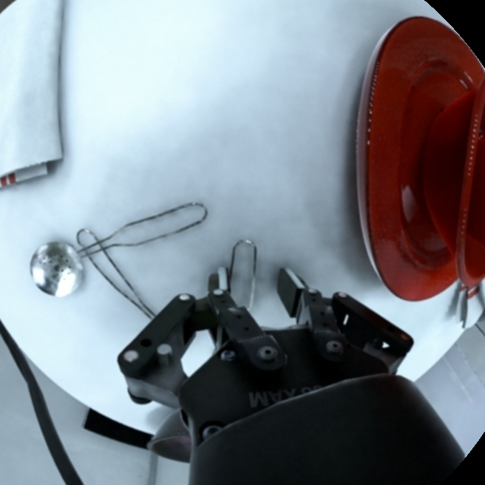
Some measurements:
How far are the pincers' tips from pixel (107, 414) (centimetres)?
Right now, pixel (107, 414) is 39.3 centimetres from the gripper tips.
teleop check: sideways distance from claw to pixel (451, 308) (centimetres)?
To be in line with pixel (451, 308), the fingertips should slide 37.0 centimetres right.
My hand camera: how far up or down to pixel (451, 308) from my aim (centimetres)?
In the tool frame, the up-or-down offset from the tool line to pixel (451, 308) is 8.7 centimetres down.
